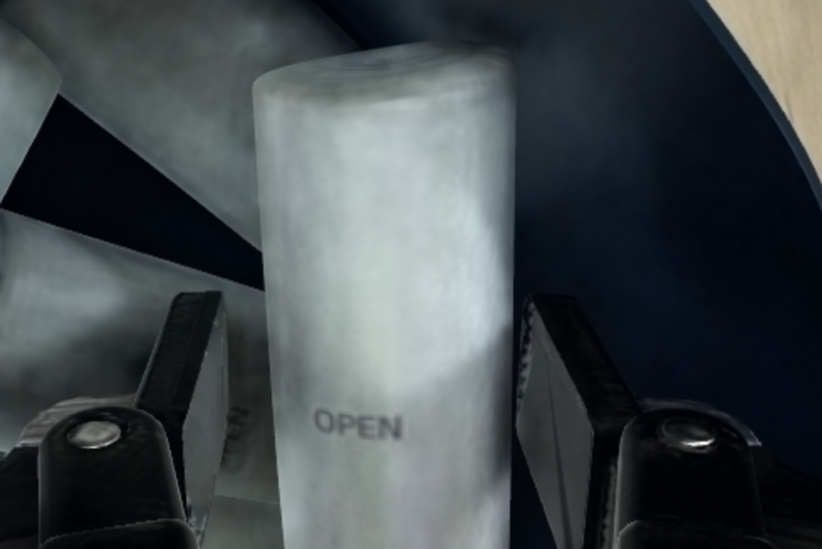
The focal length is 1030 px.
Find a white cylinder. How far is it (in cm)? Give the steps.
Position in the image: (411, 502)
Edges: (268, 345), (513, 345)
Apparent size = 513 - 268 = 245 px
True size ~ 3.2 cm
Distance = focal length * true size / apparent size = 1030 * 3.2 / 245 = 13.5 cm
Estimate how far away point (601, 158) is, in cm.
13.5
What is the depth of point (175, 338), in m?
0.125
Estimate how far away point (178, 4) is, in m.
0.131
